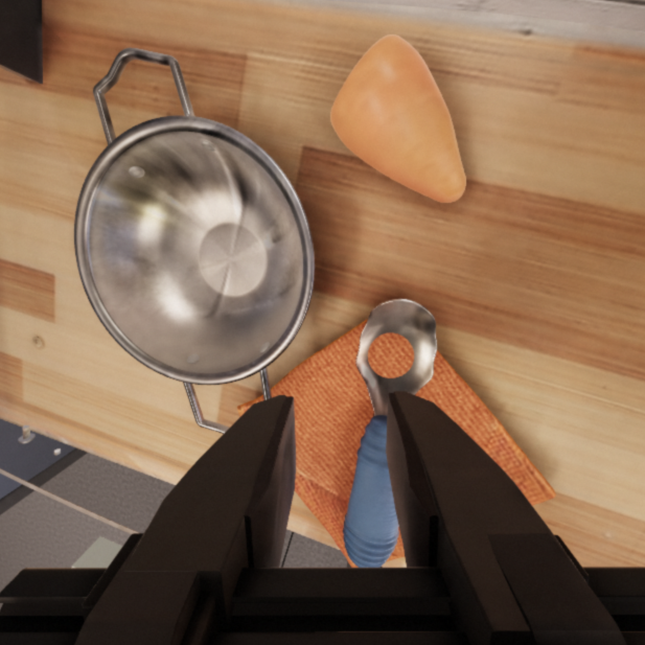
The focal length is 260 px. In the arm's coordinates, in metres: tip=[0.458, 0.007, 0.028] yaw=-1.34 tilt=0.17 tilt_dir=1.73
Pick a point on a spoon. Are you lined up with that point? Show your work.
Spoon: at (370, 540)
Going straight down, the gripper lands at: (354, 369)
Error right in the image ≈ 0.009 m
Error up in the image ≈ -0.069 m
Image right, in the arm's axes = (cos(yaw), sin(yaw)) = (cos(-1.34), sin(-1.34)) = (0.229, -0.973)
Image up, in the arm's axes = (-sin(yaw), cos(yaw)) = (0.973, 0.229)
Move = error right · image right + error up · image up = 0.009 · (0.229, -0.973) + (-0.069) · (0.973, 0.229) = (-0.065, -0.025) m
New position = tip + move = (0.458, 0.007) + (-0.065, -0.025) = (0.393, -0.018) m
Length of the move = √((-0.065)² + (-0.025)²) = 0.070 m
Lined up (within 0.02 m)? 0.070 ≥ 0.02, so no
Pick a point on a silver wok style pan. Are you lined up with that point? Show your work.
Silver wok style pan: at (191, 261)
Going straight down, the gripper lands at: (354, 369)
Error right in the image ≈ -0.080 m
Error up in the image ≈ 0.045 m
Image right, in the arm's axes = (cos(yaw), sin(yaw)) = (cos(-1.34), sin(-1.34)) = (0.229, -0.973)
Image up, in the arm's axes = (-sin(yaw), cos(yaw)) = (0.973, 0.229)
Move = error right · image right + error up · image up = -0.080 · (0.229, -0.973) + 0.045 · (0.973, 0.229) = (0.025, 0.088) m
New position = tip + move = (0.458, 0.007) + (0.025, 0.088) = (0.483, 0.095) m
Length of the move = √(0.025² + 0.088²) = 0.091 m
Lined up (within 0.02 m)? 0.091 ≥ 0.02, so no
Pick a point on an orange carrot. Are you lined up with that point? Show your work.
Orange carrot: at (419, 140)
Going straight down, the gripper lands at: (354, 369)
Error right in the image ≈ 0.020 m
Error up in the image ≈ 0.086 m
Image right, in the arm's axes = (cos(yaw), sin(yaw)) = (cos(-1.34), sin(-1.34)) = (0.229, -0.973)
Image up, in the arm's axes = (-sin(yaw), cos(yaw)) = (0.973, 0.229)
Move = error right · image right + error up · image up = 0.020 · (0.229, -0.973) + 0.086 · (0.973, 0.229) = (0.088, 0.000) m
New position = tip + move = (0.458, 0.007) + (0.088, 0.000) = (0.546, 0.007) m
Length of the move = √(0.088² + 0.000²) = 0.088 m
Lined up (within 0.02 m)? 0.088 ≥ 0.02, so no
